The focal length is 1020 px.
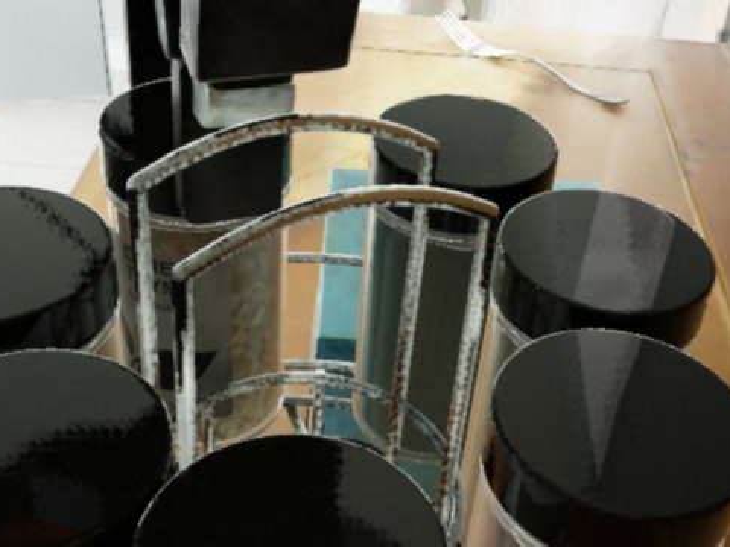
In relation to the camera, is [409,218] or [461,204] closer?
[461,204]

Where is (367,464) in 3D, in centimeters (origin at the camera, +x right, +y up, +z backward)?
(0.0, -2.9, -15.4)

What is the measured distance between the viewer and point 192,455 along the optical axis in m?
0.183

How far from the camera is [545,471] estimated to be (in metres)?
0.155

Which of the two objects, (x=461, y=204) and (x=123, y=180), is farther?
(x=123, y=180)

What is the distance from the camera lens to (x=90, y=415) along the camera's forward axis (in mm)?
159

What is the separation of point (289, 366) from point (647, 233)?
128 millimetres

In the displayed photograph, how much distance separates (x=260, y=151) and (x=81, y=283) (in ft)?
0.156

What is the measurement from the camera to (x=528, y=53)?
83.0 centimetres

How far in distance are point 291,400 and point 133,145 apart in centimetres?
9.8

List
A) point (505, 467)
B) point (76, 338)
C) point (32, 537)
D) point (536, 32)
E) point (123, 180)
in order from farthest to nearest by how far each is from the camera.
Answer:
point (536, 32) > point (123, 180) > point (76, 338) > point (505, 467) > point (32, 537)

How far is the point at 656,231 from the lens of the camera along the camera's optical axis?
0.210m

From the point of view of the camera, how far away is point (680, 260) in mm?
202

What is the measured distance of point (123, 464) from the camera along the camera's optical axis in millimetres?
151

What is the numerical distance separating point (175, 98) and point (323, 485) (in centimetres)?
8.8

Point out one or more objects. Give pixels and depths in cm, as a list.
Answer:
- wire spice rack (231, 242): 15.9 cm
- fork (484, 50): 82.4 cm

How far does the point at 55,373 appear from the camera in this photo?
166mm

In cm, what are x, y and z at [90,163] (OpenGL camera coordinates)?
(-17.5, 7.0, -65.7)
